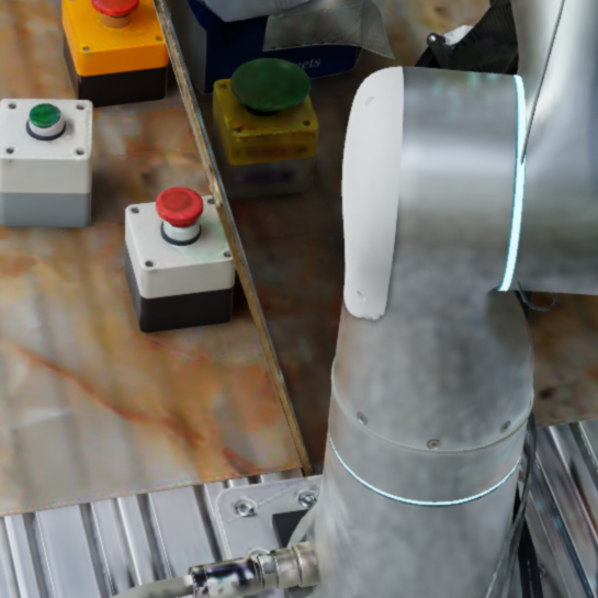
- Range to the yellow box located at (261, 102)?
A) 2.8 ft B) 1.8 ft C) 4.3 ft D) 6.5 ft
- D
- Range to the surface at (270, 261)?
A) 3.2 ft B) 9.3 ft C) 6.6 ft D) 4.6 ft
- C
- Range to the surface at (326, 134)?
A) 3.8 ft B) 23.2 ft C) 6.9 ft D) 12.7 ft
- C
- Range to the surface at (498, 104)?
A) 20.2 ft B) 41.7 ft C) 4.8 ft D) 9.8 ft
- C
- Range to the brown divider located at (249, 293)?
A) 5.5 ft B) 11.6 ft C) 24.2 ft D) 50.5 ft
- A
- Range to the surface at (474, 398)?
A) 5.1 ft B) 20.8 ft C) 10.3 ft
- A
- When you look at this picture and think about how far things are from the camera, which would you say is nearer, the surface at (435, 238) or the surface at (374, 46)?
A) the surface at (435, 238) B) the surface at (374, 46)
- A
